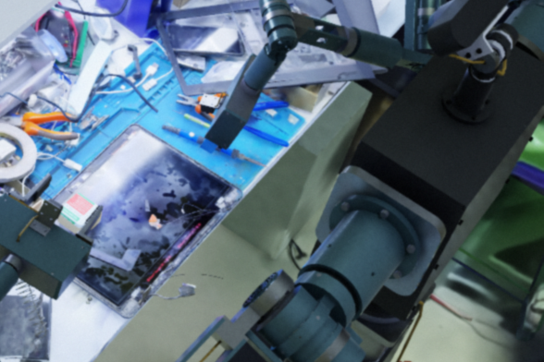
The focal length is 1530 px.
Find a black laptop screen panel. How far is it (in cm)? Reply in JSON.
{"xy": [199, 191], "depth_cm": 259.9}
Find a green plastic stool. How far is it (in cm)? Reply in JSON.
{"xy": [536, 307], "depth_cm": 341.5}
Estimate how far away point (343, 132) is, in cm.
332.8
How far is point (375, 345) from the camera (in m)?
2.34
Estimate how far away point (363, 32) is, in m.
2.55
